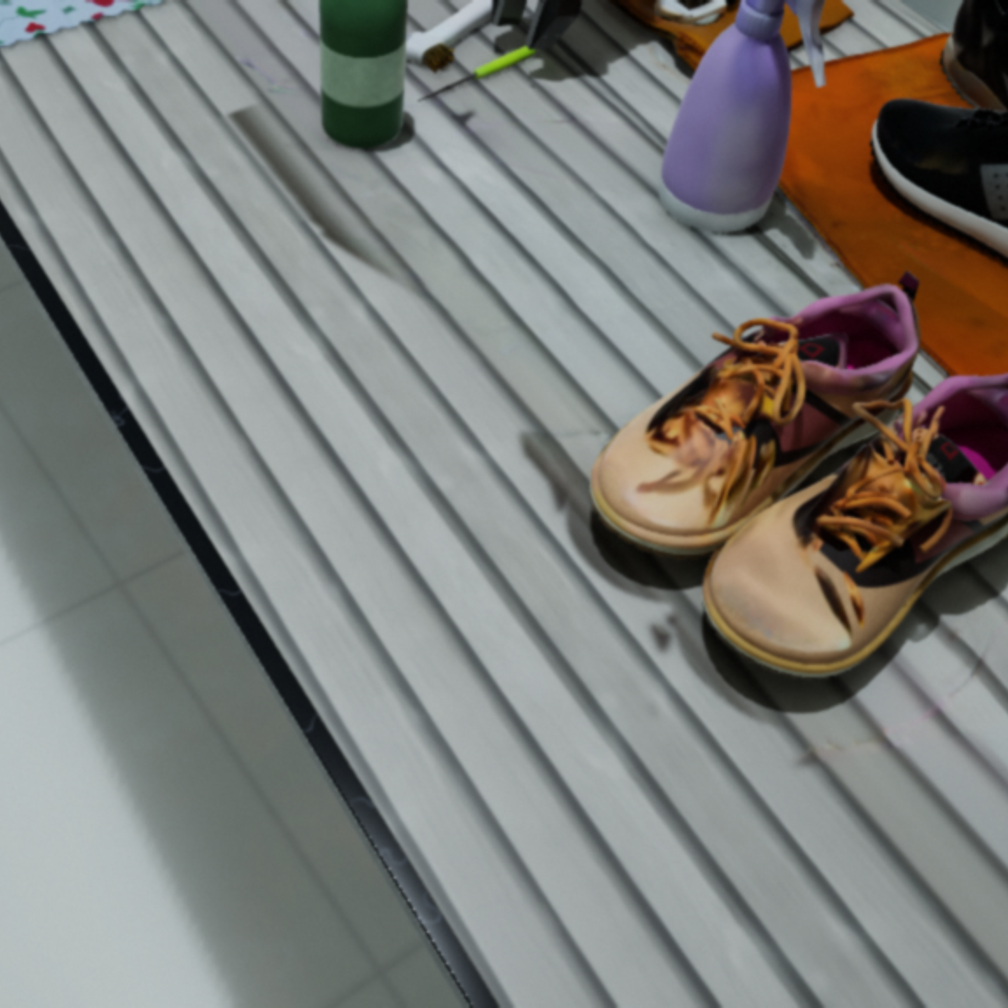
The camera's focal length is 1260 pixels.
- How long is the purple spray bottle at pixel (x=734, y=77) from one end to the other, in mm? Digits only.
= 139
- width check, the purple spray bottle at pixel (x=734, y=77) vs 100 millimeters: is it wider
= no
